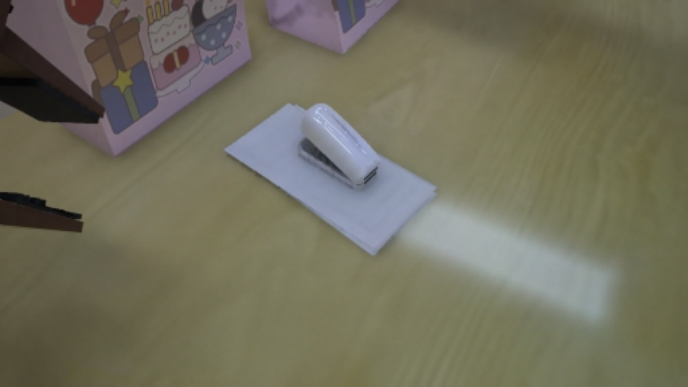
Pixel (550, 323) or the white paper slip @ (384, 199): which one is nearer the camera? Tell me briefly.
Pixel (550, 323) is nearer the lens.
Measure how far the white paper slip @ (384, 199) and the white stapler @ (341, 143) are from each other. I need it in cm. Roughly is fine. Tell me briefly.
Approximately 5 cm.
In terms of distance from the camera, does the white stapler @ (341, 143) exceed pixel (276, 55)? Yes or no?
No
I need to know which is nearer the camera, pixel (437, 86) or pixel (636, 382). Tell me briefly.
Pretty sure it's pixel (636, 382).
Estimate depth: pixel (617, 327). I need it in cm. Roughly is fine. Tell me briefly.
30 cm or so.
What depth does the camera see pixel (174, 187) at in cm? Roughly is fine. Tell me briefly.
Somewhere near 35 cm.
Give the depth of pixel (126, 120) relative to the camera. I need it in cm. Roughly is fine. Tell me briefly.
Estimated at 36 cm.
